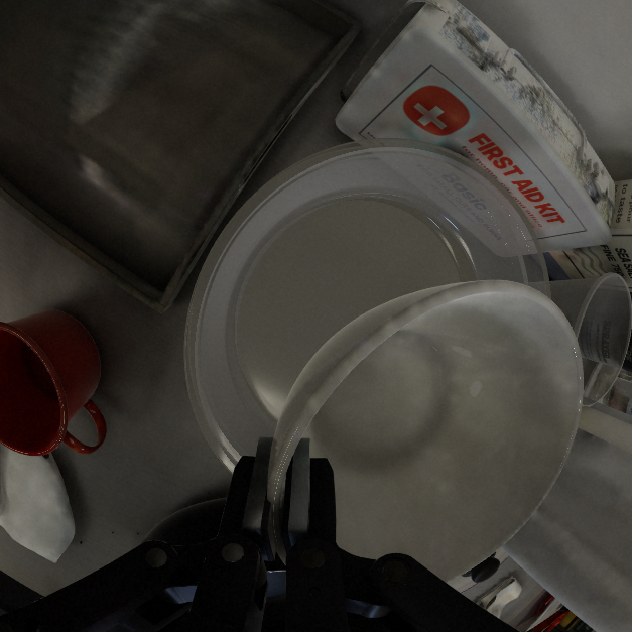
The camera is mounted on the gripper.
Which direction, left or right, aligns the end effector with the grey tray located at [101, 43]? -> left
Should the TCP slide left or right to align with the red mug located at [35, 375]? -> left
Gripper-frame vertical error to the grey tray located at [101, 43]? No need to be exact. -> up: 21 centimeters
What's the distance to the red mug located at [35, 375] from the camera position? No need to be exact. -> 21 centimeters
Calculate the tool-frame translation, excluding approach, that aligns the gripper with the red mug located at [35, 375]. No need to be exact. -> left: 23 centimeters, down: 6 centimeters
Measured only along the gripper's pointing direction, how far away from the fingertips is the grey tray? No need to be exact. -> 17 centimeters
